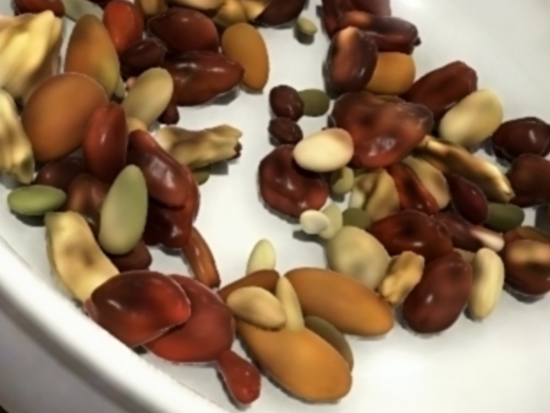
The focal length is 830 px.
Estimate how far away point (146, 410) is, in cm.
7.2
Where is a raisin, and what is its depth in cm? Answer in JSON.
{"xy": [295, 191], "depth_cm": 16.0}
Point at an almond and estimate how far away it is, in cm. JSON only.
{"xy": [311, 360], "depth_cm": 13.3}
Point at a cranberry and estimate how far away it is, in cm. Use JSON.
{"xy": [175, 26], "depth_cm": 16.9}
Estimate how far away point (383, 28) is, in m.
0.18
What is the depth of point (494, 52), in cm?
19.3
